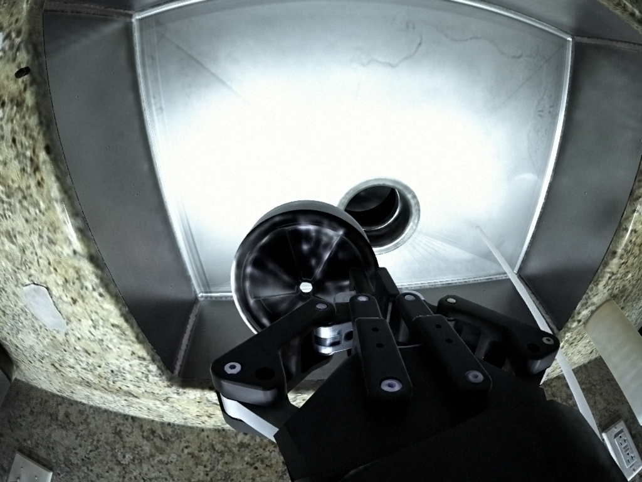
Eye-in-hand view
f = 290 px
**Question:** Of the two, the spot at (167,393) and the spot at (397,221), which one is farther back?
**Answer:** the spot at (397,221)

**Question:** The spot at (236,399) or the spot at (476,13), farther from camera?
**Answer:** the spot at (476,13)

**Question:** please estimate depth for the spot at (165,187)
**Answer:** 30.8 centimetres

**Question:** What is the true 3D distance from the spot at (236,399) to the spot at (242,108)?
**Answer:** 27.4 centimetres

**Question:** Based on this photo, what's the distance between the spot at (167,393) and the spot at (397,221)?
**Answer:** 37.8 centimetres

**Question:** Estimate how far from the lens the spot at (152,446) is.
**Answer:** 30.4 centimetres

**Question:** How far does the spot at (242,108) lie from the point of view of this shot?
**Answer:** 27.1 centimetres

